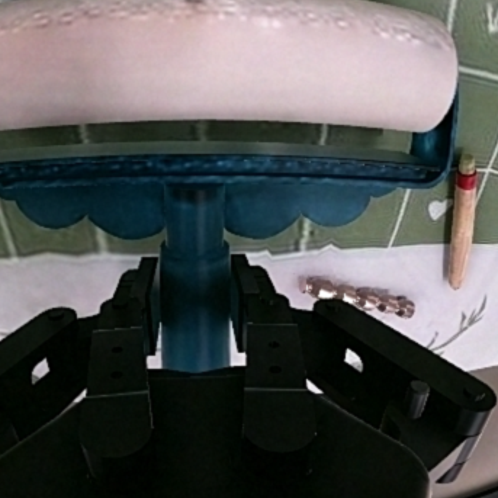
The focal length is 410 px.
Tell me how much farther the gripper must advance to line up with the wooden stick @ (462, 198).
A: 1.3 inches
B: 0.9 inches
B
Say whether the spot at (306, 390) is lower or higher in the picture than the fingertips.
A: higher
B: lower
B
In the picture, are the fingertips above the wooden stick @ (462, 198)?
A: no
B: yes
A
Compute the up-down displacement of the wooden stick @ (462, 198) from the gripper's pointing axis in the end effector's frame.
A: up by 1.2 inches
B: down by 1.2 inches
A
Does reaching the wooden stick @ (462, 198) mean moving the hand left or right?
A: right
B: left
A
